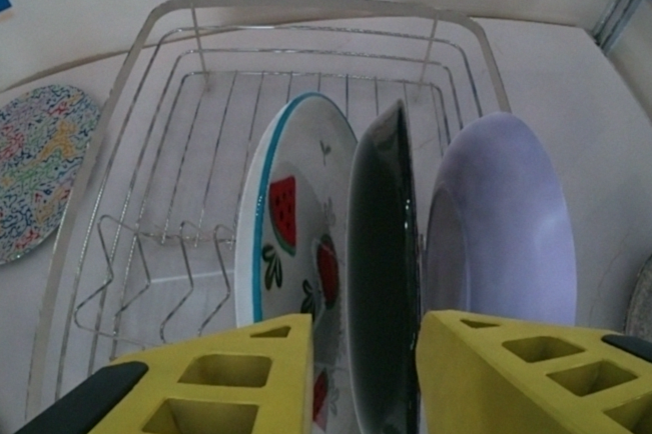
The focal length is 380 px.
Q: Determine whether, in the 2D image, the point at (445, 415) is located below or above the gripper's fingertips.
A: below
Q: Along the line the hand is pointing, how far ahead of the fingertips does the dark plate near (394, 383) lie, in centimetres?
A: 1.7 centimetres
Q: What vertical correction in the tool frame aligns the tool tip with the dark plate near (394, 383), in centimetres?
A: down 3.8 centimetres
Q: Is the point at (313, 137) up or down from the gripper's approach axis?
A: up
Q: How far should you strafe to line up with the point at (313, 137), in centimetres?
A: left 1.0 centimetres
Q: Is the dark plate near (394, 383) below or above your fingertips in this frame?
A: below
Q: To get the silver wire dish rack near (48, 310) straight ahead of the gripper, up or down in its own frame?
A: down
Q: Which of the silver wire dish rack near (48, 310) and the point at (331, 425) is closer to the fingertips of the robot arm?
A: the point at (331, 425)
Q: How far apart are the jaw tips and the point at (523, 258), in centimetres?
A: 7.3 centimetres
